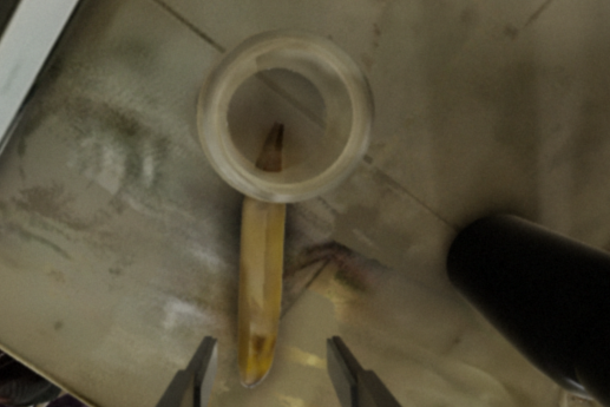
- does the tool need to go right to center on the spot at pixel 243,267
Yes or no?
= No
- does the tool need to go right to center on the yellow banana near 254,333
Yes or no?
= No
- does the tool need to go right to center on the spot at pixel 516,242
Yes or no?
= Yes
- What is the depth value of the translucent jar near 269,67? Answer in centimetres. Roughly is fine.
= 24
- With 4 cm more along my pointing direction, would I still be short of the yellow banana near 254,333? Yes or no?
= Yes
- Q: Based on the wrist camera image, which vertical direction must the end effector shift to point directly at the spot at pixel 516,242?
= up
- My camera shows the translucent jar near 269,67; should I move up or down in this frame to point straight at it?
= up
- Is the spot at pixel 516,242 beyond where the jaws end up after a 1.3 cm advance along their pointing direction? Yes or no?
= Yes
